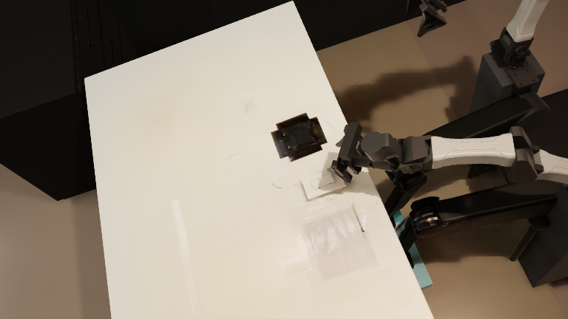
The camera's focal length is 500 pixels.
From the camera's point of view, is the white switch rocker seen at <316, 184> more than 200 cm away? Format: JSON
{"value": false}
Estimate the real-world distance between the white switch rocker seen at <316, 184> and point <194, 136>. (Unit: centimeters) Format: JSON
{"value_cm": 45}
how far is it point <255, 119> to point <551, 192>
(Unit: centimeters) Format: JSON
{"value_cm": 91}
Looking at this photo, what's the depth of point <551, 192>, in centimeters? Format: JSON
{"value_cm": 147}
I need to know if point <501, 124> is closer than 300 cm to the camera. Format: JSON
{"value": true}
